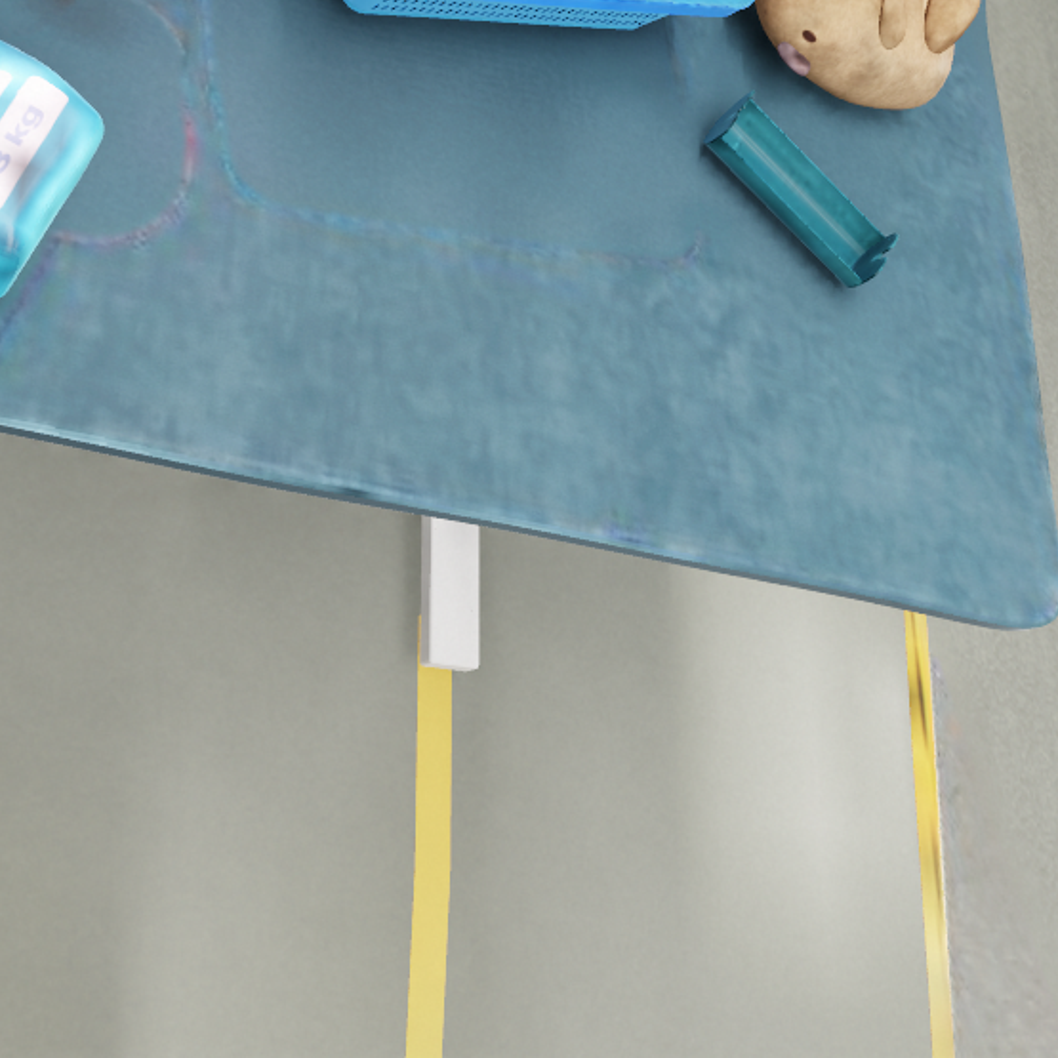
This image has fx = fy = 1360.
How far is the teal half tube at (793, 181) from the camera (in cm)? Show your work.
True span ≈ 17.8 cm
Edge pixels: (724, 112), (882, 270)
Apparent span = √((882 - 724)² + (270 - 112)²) = 223 px
Depth = focal length × true span / apparent span = 1360 × 17.8 / 223 = 108.6 cm
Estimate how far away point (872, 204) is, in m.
1.17
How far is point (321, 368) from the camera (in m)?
0.87
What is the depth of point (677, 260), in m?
1.05
